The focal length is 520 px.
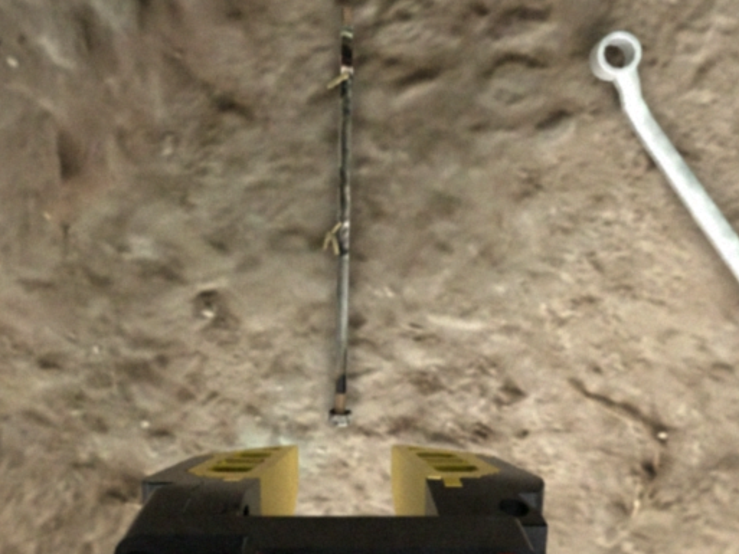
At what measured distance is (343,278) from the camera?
233 millimetres

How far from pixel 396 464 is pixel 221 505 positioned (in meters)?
0.08

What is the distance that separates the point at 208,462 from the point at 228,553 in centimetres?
4.9

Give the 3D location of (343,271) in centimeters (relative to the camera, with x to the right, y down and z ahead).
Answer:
(-1.2, -0.3, 23.3)

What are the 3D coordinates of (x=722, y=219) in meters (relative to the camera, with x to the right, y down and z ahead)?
(0.153, -0.025, 0.233)

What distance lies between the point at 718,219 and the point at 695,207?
1.1cm

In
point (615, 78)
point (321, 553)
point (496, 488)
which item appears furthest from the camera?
point (615, 78)

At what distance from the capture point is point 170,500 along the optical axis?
9.7cm

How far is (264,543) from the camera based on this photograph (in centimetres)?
8.6

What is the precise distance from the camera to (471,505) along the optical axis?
10.5cm

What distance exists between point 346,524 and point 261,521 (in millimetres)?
15

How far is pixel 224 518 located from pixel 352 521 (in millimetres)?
23

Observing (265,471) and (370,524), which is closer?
(370,524)

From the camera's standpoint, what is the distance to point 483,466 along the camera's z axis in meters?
0.13

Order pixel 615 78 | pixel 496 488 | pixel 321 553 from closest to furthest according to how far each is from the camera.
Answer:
pixel 321 553, pixel 496 488, pixel 615 78

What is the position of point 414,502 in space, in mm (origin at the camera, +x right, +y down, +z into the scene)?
(11, 56, 131)

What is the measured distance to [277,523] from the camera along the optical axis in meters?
0.09

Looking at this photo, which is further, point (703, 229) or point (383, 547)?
point (703, 229)

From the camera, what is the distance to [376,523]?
0.09 m

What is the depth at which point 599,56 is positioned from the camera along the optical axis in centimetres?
21.6

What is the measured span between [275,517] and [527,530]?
4.7 cm

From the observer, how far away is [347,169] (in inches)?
8.98

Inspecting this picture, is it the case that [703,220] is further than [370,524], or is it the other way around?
[703,220]
